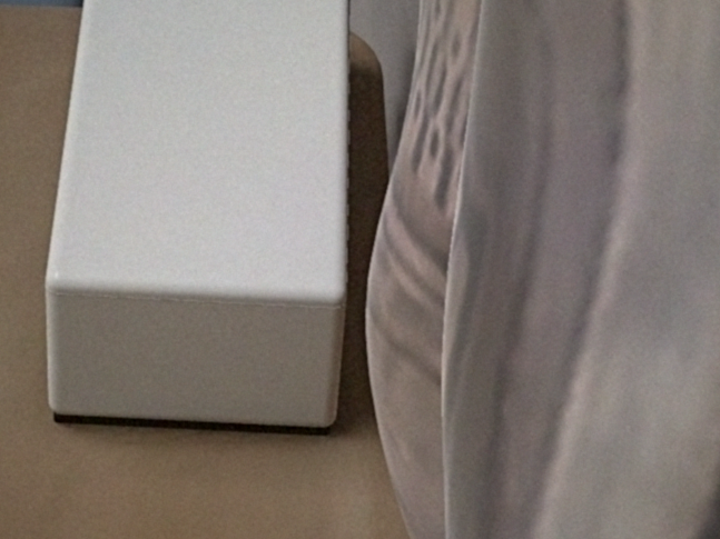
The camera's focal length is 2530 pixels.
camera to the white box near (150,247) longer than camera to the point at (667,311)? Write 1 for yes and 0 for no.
1

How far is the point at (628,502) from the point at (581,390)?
Around 1.4cm.

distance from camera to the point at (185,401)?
About 56.0cm from the camera.

